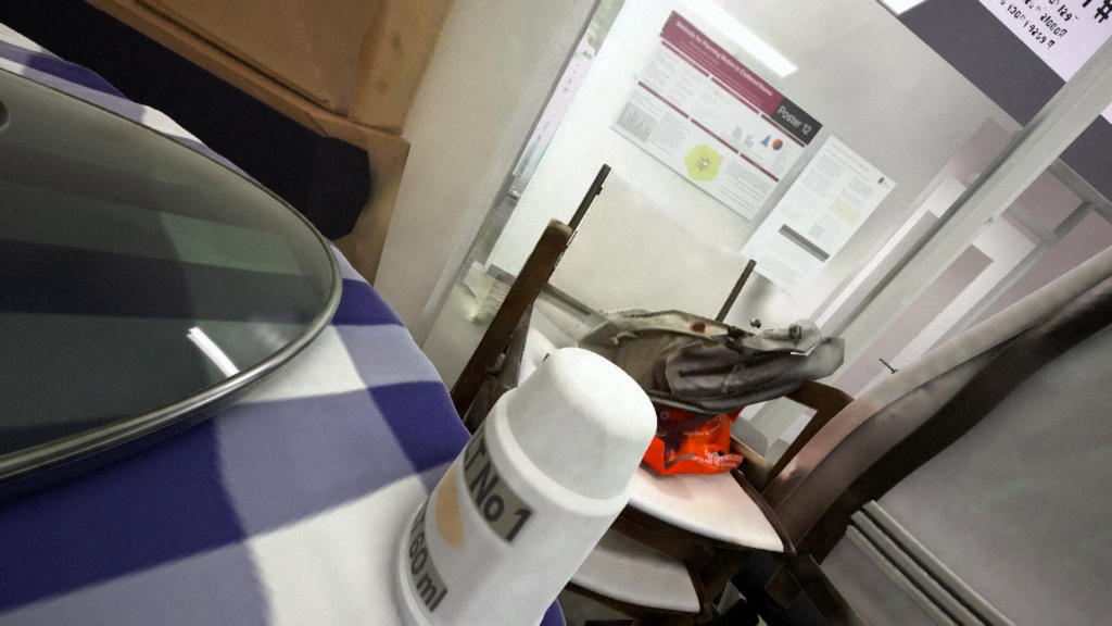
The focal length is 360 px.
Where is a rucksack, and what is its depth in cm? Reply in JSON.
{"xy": [646, 343], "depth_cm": 63.8}
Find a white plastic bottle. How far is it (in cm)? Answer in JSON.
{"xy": [531, 472], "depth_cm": 7.0}
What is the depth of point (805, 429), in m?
0.556
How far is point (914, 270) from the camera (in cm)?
96.1
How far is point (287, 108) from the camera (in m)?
0.439
